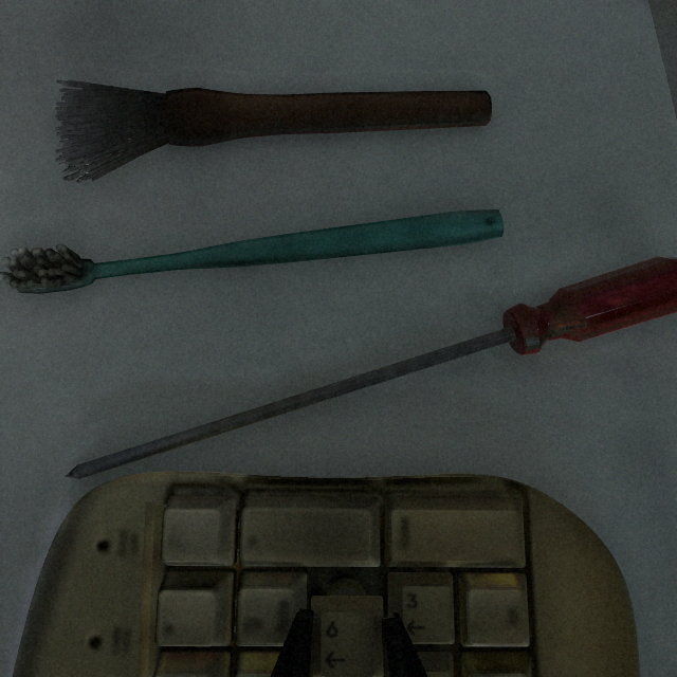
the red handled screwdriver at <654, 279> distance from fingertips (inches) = 5
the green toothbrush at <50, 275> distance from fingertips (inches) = 5
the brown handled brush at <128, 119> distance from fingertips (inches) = 7
